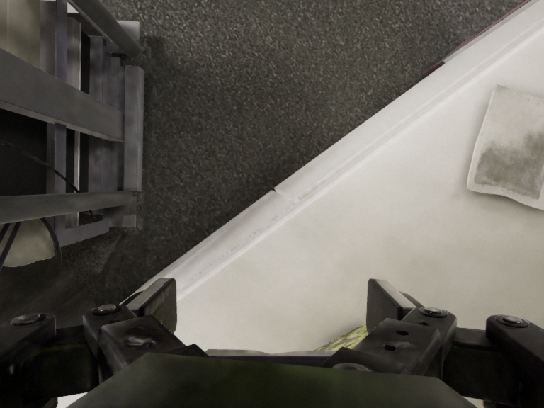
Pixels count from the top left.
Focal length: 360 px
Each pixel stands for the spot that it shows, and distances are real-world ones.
[INFO] spatial distance the spot at pixel <360, 23> to the spot at pixel <177, 146>: 27.4 in
[INFO] camera depth of the spot at pixel <177, 146>: 45.2 in
[INFO] distance camera to the spot at pixel <517, 54>: 10.5 in
[INFO] the spot at pixel <526, 158> distance from lens: 10.4 in
[INFO] the spot at pixel <142, 6> distance from the spot at pixel <140, 39>: 4.0 in
